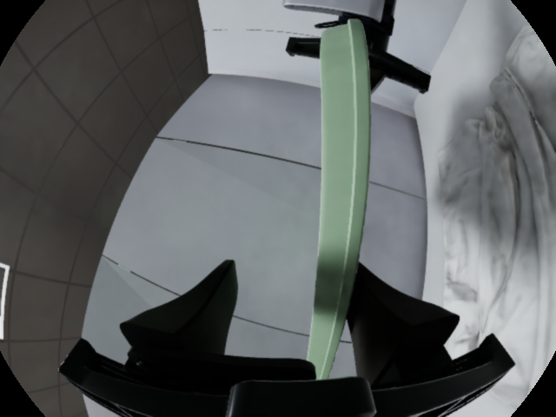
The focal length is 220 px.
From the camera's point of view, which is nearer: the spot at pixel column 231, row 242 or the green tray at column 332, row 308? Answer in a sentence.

That would be the green tray at column 332, row 308.

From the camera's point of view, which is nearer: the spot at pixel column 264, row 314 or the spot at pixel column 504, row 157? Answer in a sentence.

That would be the spot at pixel column 504, row 157.

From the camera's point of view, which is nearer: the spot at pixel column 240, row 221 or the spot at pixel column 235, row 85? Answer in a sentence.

That would be the spot at pixel column 240, row 221.

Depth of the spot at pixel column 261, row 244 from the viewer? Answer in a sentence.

It's about 47.8 cm away.

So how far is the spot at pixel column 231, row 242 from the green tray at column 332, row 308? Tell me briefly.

Looks like 41.5 cm.

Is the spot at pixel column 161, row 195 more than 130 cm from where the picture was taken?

no

